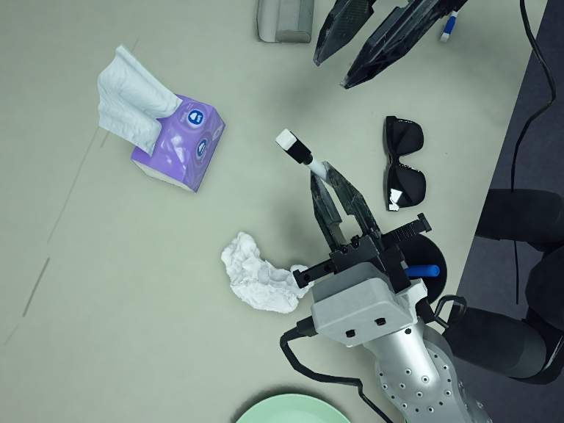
Q: What distance is the grey open glasses case @ (298, 27) from the camera at, in millimeters?
A: 520 mm.
Q: depth from camera for the purple tissue pack @ (144, 108)
(in millimeters)
A: 453 mm.
Q: What's the distance from my viewpoint to the black sunglasses @ (401, 139), in millimeters?
A: 487 mm.
Q: What distance separates the crumpled white tissue @ (244, 267) from the black sunglasses @ (401, 139), in millimeters?
A: 287 mm.
Q: Give me the depth of pixel (192, 421). (in millimeters)
A: 453 mm.
Q: Determine whether pixel (33, 279) or the crumpled white tissue @ (244, 267) is closer to the camera.
A: The crumpled white tissue @ (244, 267).
Q: Pixel (416, 255) closer than 160 mm to the lens? Answer yes or no.
A: No.
Q: Looking at this photo, what's the depth of pixel (515, 185), in millimeters?
A: 1232 mm.
